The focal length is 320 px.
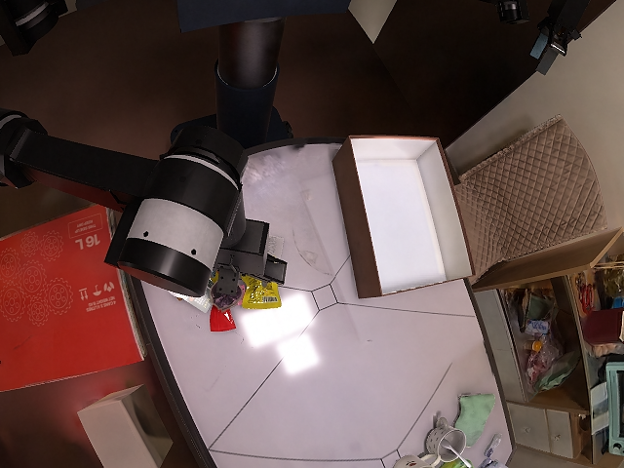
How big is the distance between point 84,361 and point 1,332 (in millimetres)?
286

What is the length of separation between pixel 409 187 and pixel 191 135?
69.7 centimetres

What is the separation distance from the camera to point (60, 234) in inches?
25.31

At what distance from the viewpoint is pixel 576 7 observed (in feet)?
1.06

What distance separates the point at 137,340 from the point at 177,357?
143mm

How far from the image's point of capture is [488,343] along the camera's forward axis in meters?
0.75

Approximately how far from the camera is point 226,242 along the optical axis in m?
0.31

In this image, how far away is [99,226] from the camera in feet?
2.21

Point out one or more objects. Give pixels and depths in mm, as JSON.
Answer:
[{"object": "open box", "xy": [415, 189], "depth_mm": 805}, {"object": "patterned mug", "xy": [436, 438], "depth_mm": 603}, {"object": "green cloth", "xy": [468, 410], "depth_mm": 658}]

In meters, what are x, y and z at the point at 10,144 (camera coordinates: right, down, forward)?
(-0.229, -0.068, 0.160)

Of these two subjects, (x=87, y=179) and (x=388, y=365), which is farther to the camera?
(x=388, y=365)

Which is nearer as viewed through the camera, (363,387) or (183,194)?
(183,194)

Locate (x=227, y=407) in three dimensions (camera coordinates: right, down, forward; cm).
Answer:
(-17.3, 35.6, 57.8)

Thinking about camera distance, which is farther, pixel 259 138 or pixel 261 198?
pixel 259 138

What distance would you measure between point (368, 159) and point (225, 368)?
592 millimetres

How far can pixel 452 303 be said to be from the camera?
2.461ft

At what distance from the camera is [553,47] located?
38.9cm

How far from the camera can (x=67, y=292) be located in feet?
2.03
